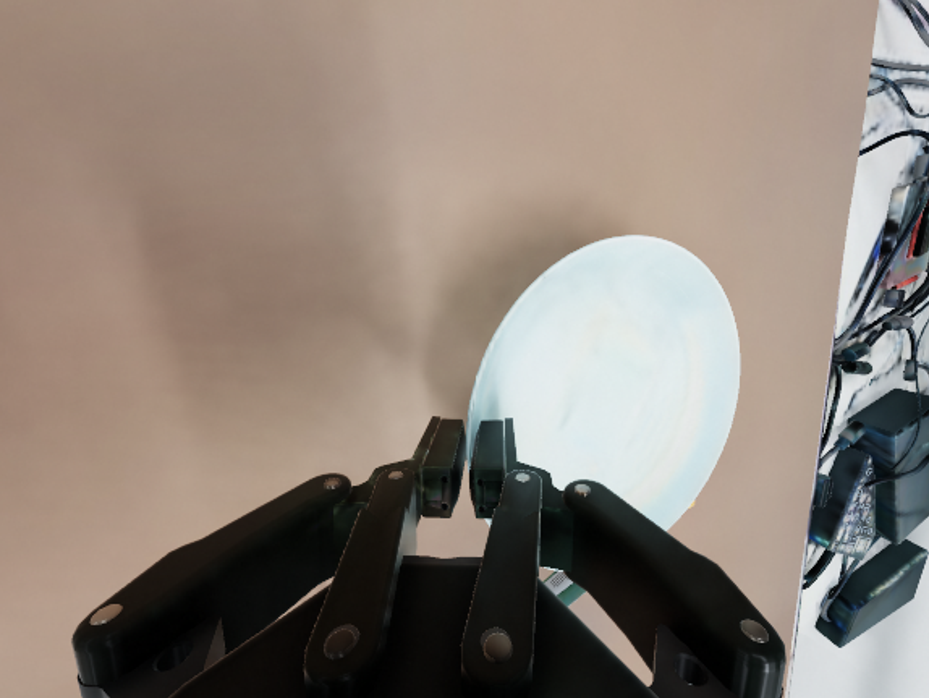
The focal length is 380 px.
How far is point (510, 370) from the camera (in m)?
0.19
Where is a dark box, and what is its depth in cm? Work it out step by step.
Pixel: (839, 535)
Edges: (834, 552), (867, 453)
Span in the image = √((867 - 834)² + (552 - 453)²) = 104 px
Physical span ≈ 11.5 cm
Depth = focal length · physical span / span in the image = 380 · 11.5 / 104 = 42.0 cm
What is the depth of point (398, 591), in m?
0.08
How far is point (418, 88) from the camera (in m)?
0.21
